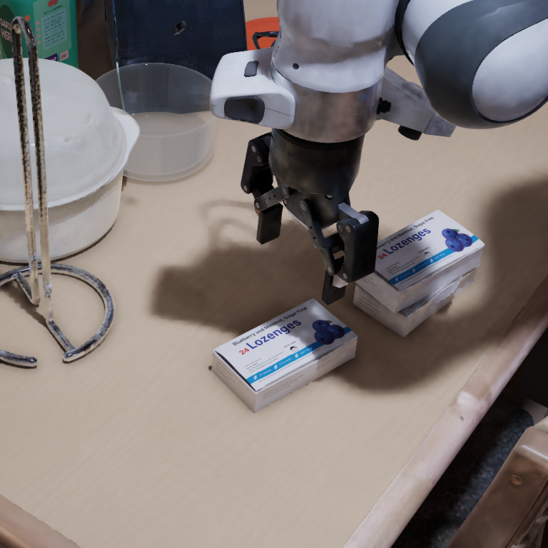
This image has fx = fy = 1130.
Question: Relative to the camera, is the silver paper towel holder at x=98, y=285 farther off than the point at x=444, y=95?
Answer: Yes

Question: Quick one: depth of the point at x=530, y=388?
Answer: Around 165.2 centimetres

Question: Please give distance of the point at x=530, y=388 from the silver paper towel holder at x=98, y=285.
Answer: Around 79.2 centimetres

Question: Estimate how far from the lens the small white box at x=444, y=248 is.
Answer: Around 109.8 centimetres

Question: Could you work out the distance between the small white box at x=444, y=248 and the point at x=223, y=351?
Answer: Around 24.7 centimetres

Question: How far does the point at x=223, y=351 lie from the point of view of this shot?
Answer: Around 101.5 centimetres

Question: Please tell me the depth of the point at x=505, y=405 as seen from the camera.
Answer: Around 143.3 centimetres

